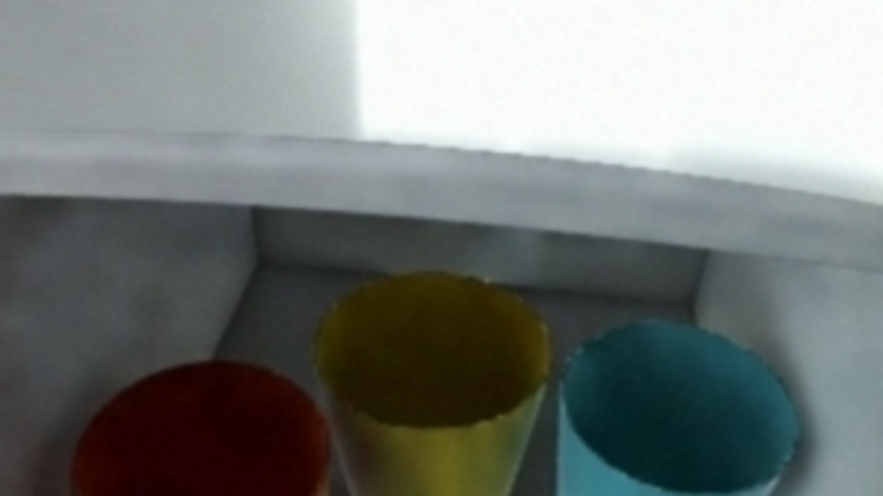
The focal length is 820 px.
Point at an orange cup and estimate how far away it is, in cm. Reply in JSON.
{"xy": [232, 457], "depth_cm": 27.7}
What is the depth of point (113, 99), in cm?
8.9
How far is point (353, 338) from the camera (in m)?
0.29
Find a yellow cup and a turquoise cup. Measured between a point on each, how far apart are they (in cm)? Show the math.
Yellow cup: pixel (454, 382), depth ≈ 32.3 cm
Turquoise cup: pixel (685, 396), depth ≈ 30.1 cm
Difference across the image ≈ 8.7 cm
Depth difference = 32.3 - 30.1 = 2.2 cm
Straight-line distance = sqrt(difference across the image^2 + depth difference^2) = sqrt(8.7^2 + 2.2^2) = 9.0 cm
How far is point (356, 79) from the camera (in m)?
0.10
